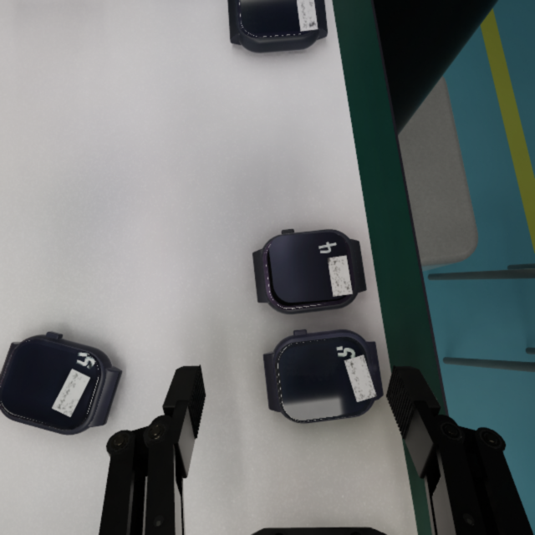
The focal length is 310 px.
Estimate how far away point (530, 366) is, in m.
0.62
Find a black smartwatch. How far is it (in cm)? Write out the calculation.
Location: (60, 396)
Endpoints: (2, 366), (113, 400)
Apparent size = √((113 − 2)² + (400 − 366)²) = 116 px
Actual size ≈ 5.5 cm
Depth = focal length × actual size ÷ apparent size = 310 × 5.5 ÷ 116 = 14.7 cm
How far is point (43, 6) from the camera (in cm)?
19.2
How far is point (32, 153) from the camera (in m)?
0.18
